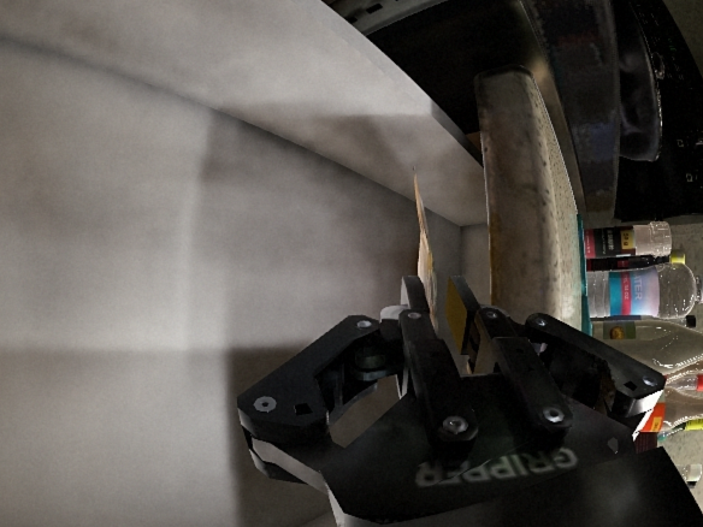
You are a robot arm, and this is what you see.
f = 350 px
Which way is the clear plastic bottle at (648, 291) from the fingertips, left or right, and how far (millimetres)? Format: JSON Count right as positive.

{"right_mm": 374}

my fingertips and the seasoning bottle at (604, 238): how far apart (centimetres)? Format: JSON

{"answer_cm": 38.6}

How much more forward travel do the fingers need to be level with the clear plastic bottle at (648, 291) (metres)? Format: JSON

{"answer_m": 0.201}

